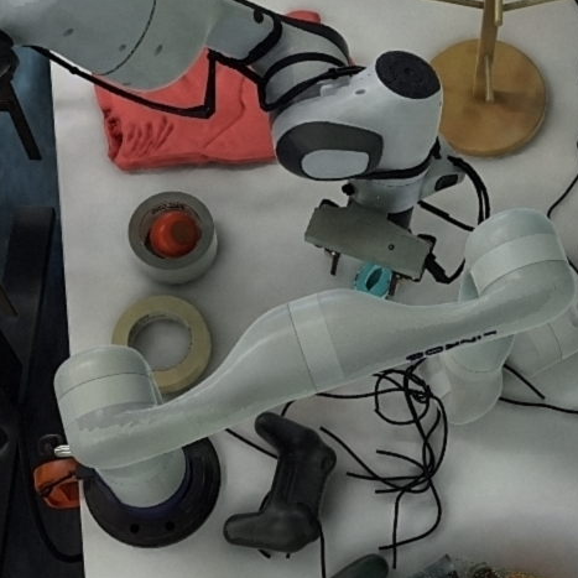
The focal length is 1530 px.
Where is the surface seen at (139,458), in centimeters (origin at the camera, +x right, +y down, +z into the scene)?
(-14.4, 16.3, 148.6)

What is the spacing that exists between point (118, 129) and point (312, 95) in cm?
43.9

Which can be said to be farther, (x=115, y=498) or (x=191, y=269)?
(x=191, y=269)

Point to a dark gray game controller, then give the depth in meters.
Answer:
(290, 524), 1.702 meters

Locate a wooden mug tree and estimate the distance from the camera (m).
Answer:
(506,105), 1.918 m

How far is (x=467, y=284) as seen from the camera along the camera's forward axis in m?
1.561

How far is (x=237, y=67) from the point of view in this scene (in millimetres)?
1627

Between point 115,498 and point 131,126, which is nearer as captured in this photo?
point 115,498

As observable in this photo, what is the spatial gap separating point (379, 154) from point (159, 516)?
49.2cm

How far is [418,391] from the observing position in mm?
1722

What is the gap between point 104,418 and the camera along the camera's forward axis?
4.746 ft

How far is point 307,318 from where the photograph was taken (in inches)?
57.16

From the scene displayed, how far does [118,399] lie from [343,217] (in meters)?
0.350

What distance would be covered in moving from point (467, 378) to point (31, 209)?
128.2cm

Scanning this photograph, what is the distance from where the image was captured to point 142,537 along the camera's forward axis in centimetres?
174.3

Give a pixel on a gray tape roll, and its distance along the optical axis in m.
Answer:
(198, 258), 1.830 m

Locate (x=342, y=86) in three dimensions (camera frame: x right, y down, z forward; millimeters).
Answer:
(54, -208, 1565)

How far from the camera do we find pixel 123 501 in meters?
1.713

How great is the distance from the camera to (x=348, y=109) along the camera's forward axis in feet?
5.101

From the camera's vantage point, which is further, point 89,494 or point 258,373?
point 89,494
